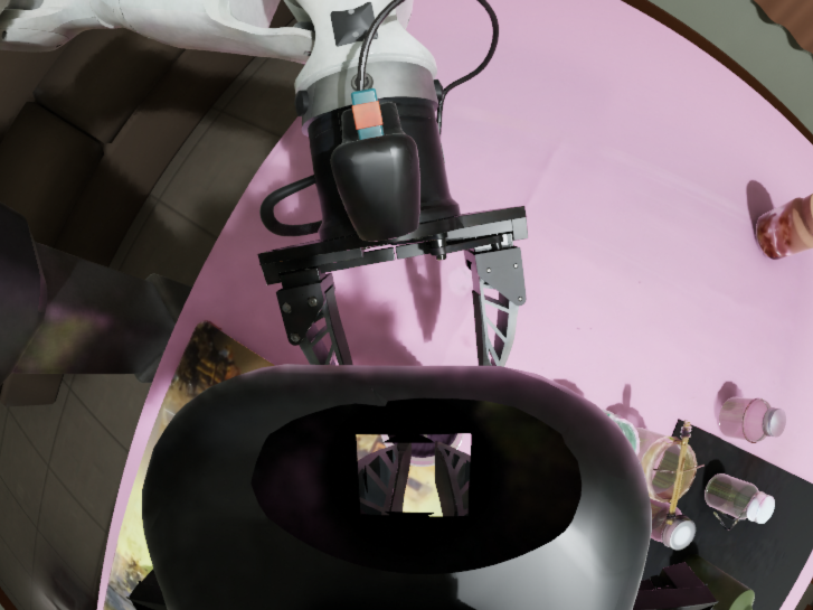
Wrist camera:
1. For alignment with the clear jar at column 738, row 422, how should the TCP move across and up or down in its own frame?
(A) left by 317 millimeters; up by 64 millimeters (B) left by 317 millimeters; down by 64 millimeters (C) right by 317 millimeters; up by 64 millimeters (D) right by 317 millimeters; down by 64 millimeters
D
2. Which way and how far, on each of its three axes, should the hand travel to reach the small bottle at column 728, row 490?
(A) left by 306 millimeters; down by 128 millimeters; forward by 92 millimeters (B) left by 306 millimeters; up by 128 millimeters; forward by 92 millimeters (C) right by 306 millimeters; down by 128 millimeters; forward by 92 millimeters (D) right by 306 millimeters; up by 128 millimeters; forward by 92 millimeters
C
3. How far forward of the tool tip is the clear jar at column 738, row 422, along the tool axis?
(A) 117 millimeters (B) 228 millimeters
A
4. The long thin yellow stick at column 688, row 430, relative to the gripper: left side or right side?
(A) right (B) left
A
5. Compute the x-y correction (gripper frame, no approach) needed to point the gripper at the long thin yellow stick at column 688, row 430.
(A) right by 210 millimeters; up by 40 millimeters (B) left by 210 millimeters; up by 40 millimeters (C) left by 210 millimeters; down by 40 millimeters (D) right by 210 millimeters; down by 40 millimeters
D
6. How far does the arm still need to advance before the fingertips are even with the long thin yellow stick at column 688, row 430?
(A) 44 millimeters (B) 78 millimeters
B
